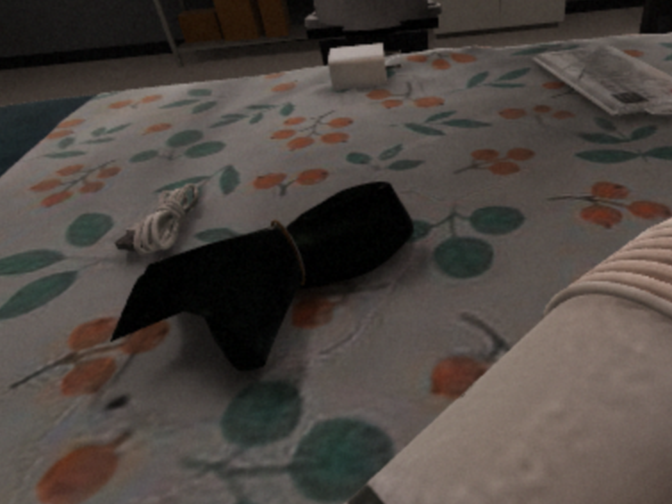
Operator: The white bundled charging cord located at x=161, y=228 further away than the white charger plug located at x=353, y=61? Answer yes or no.
Robot: No
Operator: How far is the white charger plug located at x=353, y=61 located from the dark folded cloth located at x=243, y=268? Report lengths in mm. Leave out the unit.
Robot: 330
Operator: Where along the depth axis is the spot at pixel x=669, y=433, counting from the camera? Report lengths in mm. Leave out the unit.
Robot: 75
Operator: How far apart are the spot at pixel x=542, y=253 and the white bundled charging cord located at x=161, y=228 in real space, point to point? Report lengths in mm. Leave out the unit.
Robot: 211
Operator: Camera distance of the spot at pixel x=66, y=344? Report lengths in mm. Leave out the unit.
Robot: 245
Operator: How far is the dark folded cloth located at x=243, y=268 from where the picture was taken? Report lengths in mm. Leave out the unit.
Robot: 208
